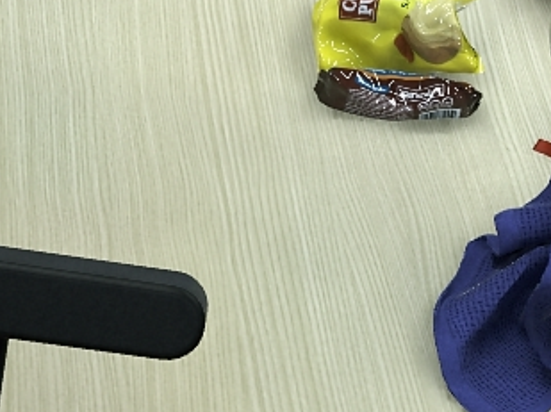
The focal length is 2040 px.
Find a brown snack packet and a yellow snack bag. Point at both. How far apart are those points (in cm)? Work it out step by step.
Brown snack packet: pixel (373, 84), depth ~ 156.6 cm
Yellow snack bag: pixel (361, 22), depth ~ 157.7 cm
Difference in the image plane ~ 4.9 cm
Depth difference = 157.7 - 156.6 = 1.1 cm
Straight-line distance = sqrt(difference in the image plane**2 + depth difference**2) = sqrt(4.9**2 + 1.1**2) = 5.0 cm
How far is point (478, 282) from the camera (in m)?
1.434
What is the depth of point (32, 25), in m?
1.571
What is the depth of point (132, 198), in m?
1.437
